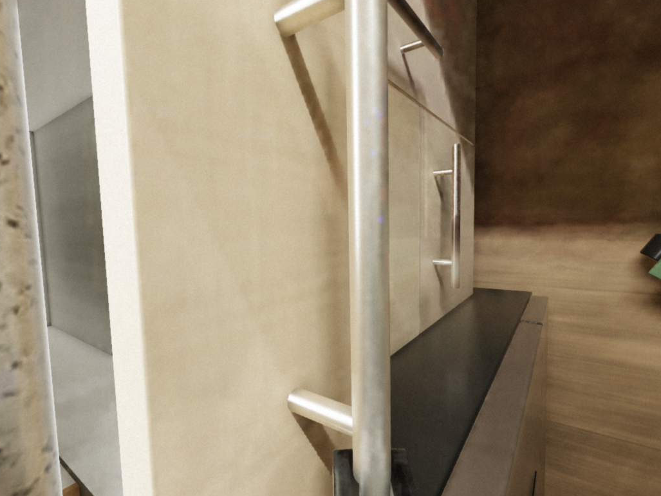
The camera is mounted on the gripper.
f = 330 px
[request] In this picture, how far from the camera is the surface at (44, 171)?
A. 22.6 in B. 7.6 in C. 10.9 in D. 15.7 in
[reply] D
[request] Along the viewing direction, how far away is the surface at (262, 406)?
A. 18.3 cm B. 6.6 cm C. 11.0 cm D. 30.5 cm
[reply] C
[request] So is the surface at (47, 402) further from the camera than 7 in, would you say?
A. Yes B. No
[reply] B
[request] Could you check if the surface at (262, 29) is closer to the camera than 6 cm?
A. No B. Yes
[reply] A
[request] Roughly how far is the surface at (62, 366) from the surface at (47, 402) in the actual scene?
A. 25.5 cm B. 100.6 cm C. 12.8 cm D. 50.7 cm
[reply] A
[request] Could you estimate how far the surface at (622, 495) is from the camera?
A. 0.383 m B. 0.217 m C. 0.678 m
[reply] C
